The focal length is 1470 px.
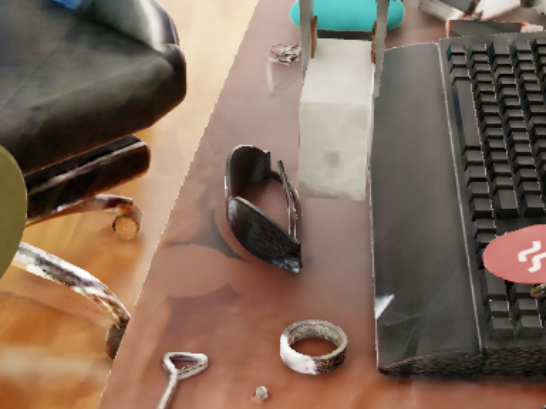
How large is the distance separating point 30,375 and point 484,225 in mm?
1211

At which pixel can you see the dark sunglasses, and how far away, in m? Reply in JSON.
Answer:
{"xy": [256, 166], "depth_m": 1.170}

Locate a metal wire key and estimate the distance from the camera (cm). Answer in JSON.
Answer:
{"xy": [199, 355], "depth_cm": 98.0}

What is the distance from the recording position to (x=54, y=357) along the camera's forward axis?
2.176 metres

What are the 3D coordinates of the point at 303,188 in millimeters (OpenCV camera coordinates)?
(21, -11, 1021)

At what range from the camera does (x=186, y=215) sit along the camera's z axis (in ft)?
3.734

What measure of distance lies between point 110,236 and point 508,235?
4.841 feet

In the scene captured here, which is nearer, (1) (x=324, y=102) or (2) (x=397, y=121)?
(1) (x=324, y=102)

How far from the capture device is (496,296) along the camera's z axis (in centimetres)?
98.8

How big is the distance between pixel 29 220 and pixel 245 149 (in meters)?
0.816

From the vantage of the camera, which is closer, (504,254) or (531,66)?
(504,254)

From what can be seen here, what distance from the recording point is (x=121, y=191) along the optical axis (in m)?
2.580

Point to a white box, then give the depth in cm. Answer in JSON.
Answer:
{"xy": [344, 97], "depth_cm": 99.1}

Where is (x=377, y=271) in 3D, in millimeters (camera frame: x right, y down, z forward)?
(75, 49, 1060)

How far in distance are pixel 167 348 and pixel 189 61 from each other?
2.062 metres

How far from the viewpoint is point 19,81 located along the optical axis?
1894mm

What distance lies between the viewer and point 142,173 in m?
2.016

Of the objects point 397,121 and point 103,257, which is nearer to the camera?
point 397,121

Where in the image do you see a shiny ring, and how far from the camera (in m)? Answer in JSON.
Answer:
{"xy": [303, 364], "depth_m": 0.965}

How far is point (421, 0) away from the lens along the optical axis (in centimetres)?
145.7

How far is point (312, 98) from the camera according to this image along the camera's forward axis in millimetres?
989
